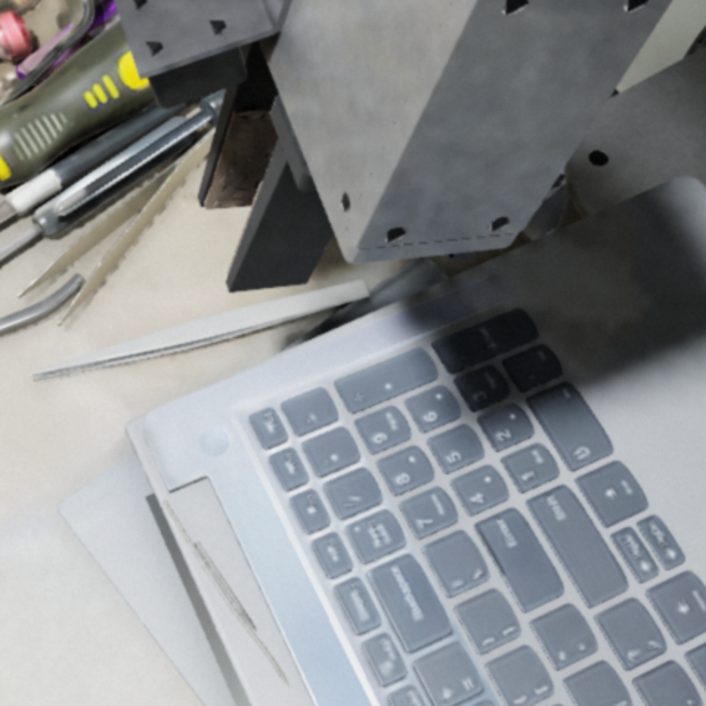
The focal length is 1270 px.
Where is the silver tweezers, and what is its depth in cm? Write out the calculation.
Pixel: (207, 327)
Endpoints: (31, 373), (367, 289)
Span in pixels = sqrt((367 - 31)**2 + (373 - 289)**2) = 346 px
Actual span ~ 12.0 cm
Distance = focal length * actual span / span in pixels = 1270 * 12.0 / 346 = 44.0 cm
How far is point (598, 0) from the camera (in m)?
0.233
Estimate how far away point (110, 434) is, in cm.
42.3
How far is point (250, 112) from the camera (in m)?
0.368
